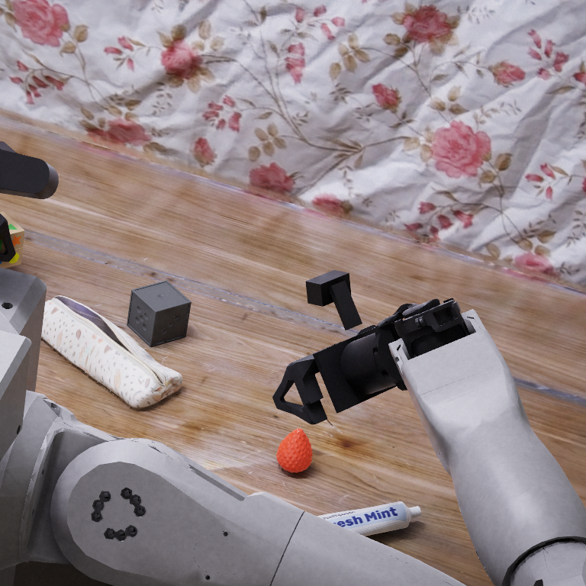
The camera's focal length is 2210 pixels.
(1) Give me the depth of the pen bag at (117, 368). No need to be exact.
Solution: 2.6 m, roughly.
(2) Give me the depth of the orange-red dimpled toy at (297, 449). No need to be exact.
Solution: The camera is 2.5 m from the orange-red dimpled toy at (297, 449).
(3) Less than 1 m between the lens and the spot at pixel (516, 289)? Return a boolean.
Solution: false
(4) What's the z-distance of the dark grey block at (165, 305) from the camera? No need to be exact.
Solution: Depth: 2.7 m.
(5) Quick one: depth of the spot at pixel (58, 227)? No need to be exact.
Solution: Approximately 2.9 m.
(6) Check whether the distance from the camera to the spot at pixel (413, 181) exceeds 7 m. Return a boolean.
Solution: false
